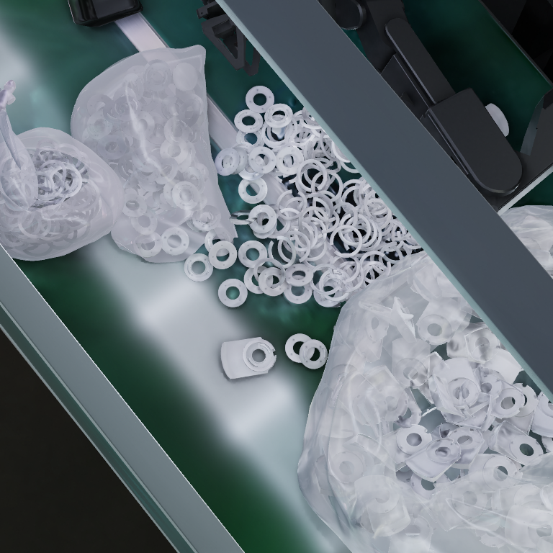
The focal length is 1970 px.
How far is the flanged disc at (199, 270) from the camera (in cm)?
312.5
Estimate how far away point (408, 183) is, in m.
2.023
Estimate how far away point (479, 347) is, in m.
3.038
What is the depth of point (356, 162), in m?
2.032
